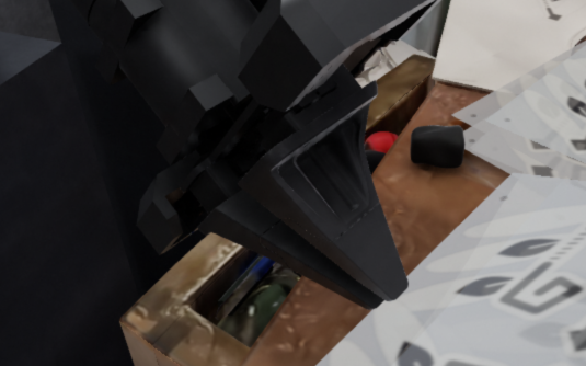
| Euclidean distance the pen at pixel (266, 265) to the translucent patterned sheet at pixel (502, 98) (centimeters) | 19.3 |
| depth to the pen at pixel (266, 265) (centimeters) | 46.6 |
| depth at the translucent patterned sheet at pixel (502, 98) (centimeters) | 43.4 |
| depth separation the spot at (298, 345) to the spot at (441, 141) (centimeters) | 7.8 |
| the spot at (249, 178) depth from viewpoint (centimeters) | 23.1 |
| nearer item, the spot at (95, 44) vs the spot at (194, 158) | spot at (194, 158) |
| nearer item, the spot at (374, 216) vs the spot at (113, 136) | spot at (374, 216) |
